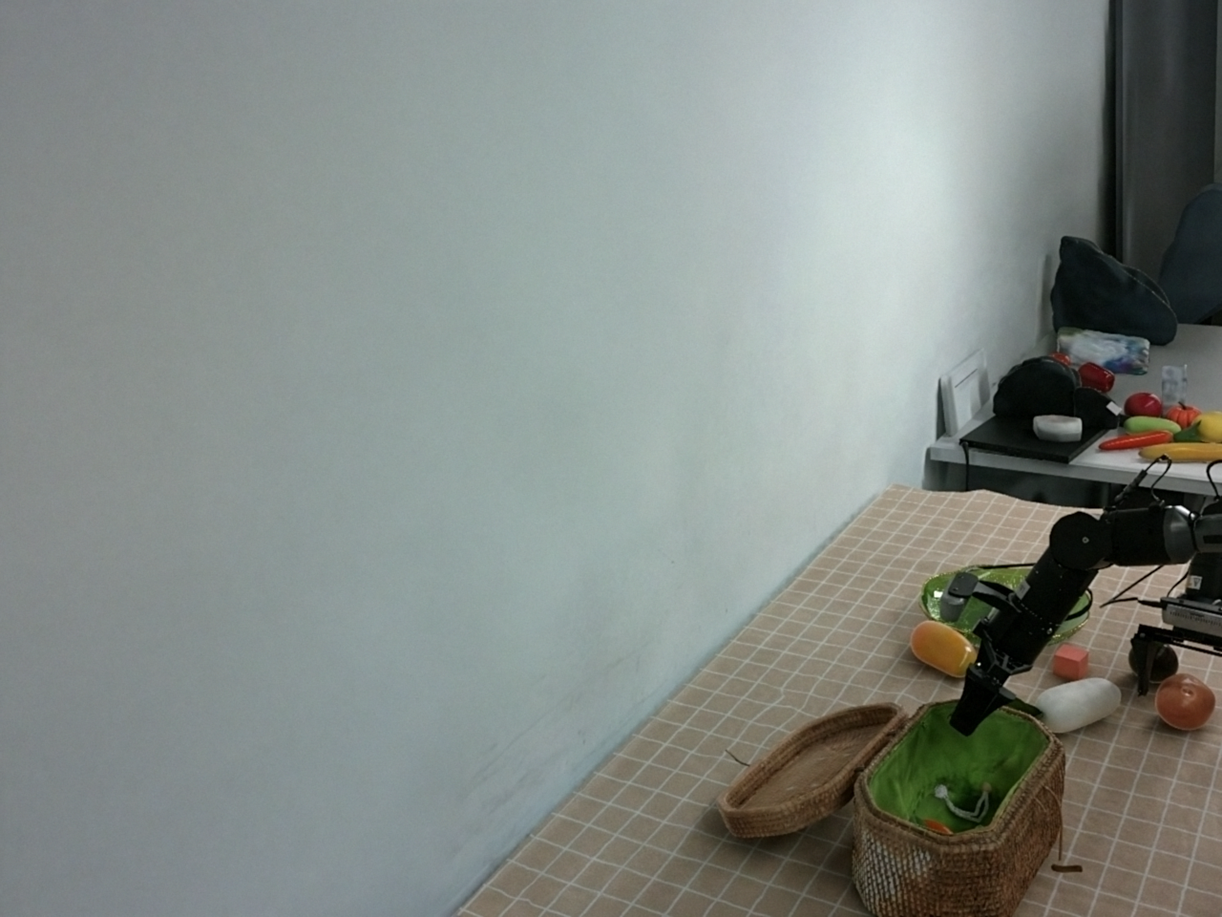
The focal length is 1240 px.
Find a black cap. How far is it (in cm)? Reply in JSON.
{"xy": [1042, 390], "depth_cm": 267.6}
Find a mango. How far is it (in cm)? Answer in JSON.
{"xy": [936, 643], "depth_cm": 172.0}
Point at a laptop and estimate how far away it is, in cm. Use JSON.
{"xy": [994, 433], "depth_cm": 264.2}
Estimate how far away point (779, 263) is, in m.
1.902
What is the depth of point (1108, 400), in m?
2.593
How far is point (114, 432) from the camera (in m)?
0.922
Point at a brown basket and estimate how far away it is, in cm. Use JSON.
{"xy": [1011, 760], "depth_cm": 140.6}
